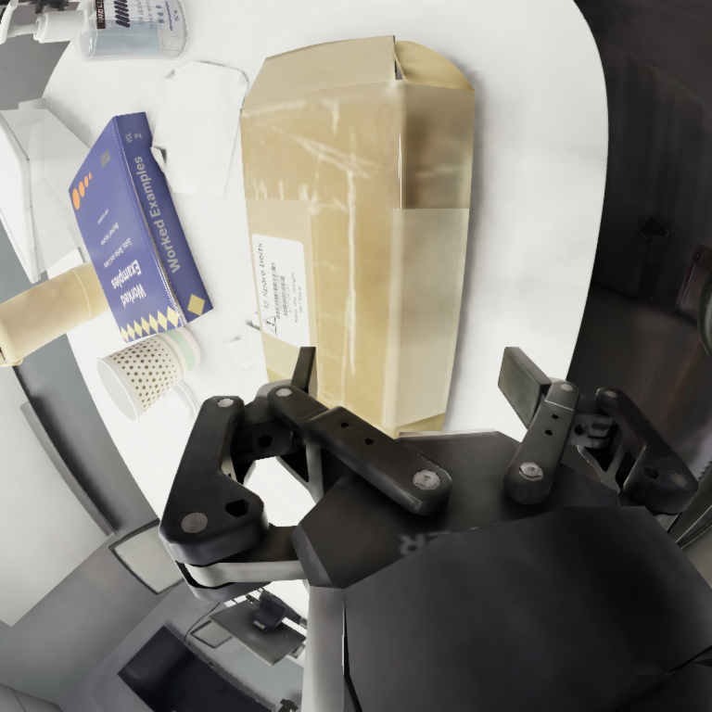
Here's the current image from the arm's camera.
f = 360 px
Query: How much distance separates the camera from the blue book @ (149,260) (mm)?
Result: 317
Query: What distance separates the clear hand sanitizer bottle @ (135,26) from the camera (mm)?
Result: 168
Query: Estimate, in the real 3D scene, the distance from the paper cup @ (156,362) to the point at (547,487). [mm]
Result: 398
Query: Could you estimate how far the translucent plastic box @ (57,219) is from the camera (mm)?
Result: 368
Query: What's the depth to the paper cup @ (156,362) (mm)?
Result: 365
